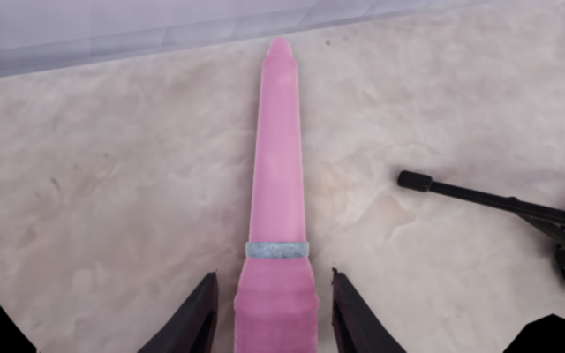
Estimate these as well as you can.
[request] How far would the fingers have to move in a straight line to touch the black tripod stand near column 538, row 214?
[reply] 14.3 centimetres
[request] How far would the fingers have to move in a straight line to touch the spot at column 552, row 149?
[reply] 24.1 centimetres
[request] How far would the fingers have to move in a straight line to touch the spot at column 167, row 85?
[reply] 18.6 centimetres
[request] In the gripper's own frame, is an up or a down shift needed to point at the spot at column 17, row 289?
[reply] down
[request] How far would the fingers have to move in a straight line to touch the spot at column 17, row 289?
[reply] 17.4 centimetres
